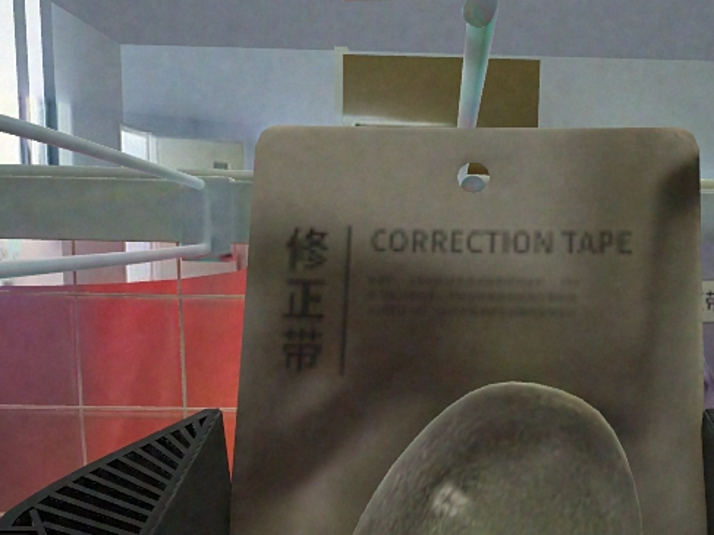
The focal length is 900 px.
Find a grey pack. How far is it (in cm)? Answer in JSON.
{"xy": [449, 329], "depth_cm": 18.3}
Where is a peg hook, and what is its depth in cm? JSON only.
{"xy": [197, 210], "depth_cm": 42.4}
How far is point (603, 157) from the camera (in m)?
0.187
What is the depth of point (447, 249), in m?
0.186
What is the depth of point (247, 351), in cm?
18.5
